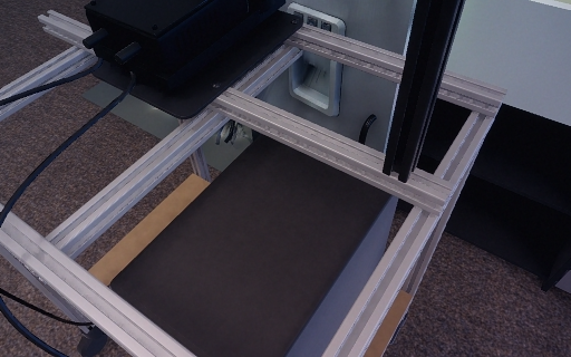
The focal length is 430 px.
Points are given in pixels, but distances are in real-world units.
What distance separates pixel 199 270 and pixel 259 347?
0.084m

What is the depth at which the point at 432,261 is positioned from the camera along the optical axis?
845mm

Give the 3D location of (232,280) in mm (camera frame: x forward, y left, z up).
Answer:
(354, 44, -84)

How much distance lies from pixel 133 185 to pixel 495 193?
2.626ft

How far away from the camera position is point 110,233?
91.5 cm

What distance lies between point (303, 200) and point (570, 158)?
1.934ft

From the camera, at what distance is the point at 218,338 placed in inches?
12.73

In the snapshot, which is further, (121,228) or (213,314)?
(121,228)

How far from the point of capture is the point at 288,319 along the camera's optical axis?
1.085 ft

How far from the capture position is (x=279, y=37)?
438 mm

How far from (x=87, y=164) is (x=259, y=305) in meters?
0.859

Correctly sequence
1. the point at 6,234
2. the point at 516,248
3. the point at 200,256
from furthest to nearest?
1. the point at 516,248
2. the point at 200,256
3. the point at 6,234

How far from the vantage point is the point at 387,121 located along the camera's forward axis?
2.289ft

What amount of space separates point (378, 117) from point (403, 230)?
42.3cm

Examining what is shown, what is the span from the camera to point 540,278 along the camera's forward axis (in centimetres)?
81.4

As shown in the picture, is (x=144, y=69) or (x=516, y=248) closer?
(x=144, y=69)

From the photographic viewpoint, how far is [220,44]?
0.400 m

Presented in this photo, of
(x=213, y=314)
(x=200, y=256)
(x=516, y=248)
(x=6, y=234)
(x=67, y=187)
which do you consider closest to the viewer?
(x=6, y=234)

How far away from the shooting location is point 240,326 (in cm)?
32.9

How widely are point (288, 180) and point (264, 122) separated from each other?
0.254ft

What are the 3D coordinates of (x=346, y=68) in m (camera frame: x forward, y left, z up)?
(0.689, -0.098, 0.177)

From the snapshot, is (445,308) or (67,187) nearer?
(445,308)

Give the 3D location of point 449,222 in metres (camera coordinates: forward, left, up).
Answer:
(0.867, -0.334, -0.089)
